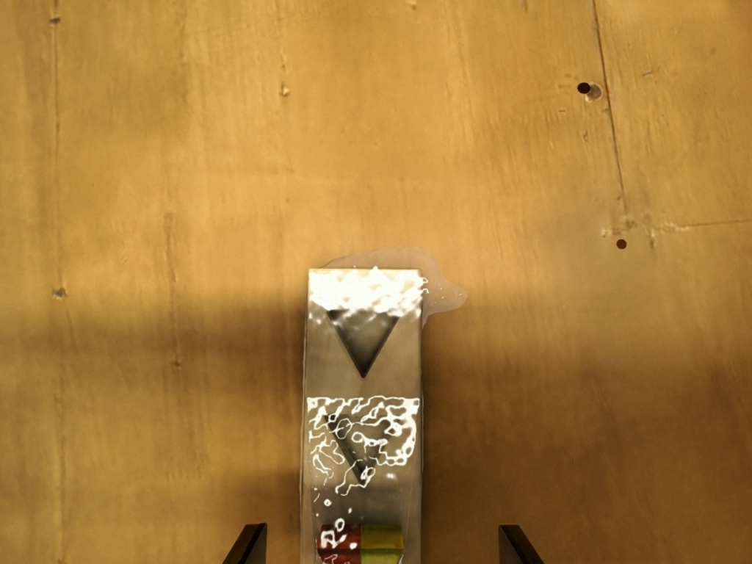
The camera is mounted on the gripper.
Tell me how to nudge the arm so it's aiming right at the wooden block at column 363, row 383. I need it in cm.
left 0.8, then up 5.3
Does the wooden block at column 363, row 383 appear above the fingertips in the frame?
yes
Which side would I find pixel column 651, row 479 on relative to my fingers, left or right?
right
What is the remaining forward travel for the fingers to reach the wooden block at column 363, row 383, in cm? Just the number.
1.0
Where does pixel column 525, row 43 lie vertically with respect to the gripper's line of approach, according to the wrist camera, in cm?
up 23.7
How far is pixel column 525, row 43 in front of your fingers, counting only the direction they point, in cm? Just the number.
2.5
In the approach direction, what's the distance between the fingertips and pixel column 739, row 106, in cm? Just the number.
2.7
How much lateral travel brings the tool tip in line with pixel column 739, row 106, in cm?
right 20.2
